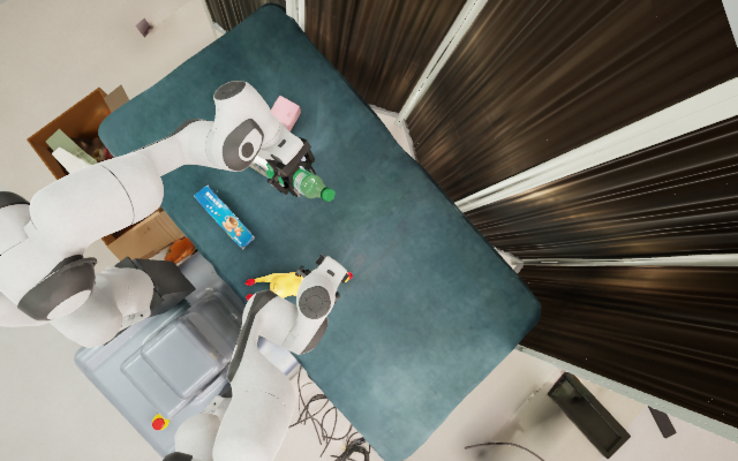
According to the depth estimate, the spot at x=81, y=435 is 1.88 meters from the camera.
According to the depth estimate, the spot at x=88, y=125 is 1.78 meters from the camera.
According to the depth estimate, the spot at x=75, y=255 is 0.66 meters from the camera.
